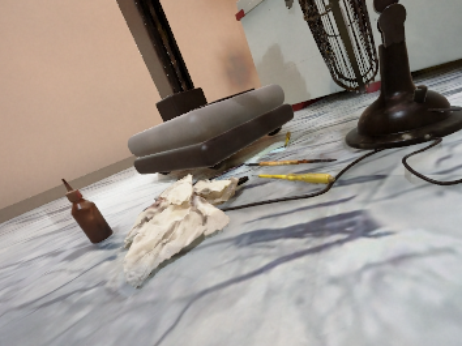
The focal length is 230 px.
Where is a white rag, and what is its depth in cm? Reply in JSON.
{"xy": [180, 223], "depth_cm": 38.1}
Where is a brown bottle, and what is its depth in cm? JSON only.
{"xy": [86, 217], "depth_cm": 48.3}
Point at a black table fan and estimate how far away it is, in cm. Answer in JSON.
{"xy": [410, 114], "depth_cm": 42.8}
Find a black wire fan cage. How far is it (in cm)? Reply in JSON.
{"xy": [313, 17], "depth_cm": 32.4}
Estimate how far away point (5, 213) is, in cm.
135.9
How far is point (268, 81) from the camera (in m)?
1.465
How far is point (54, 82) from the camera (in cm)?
147.8
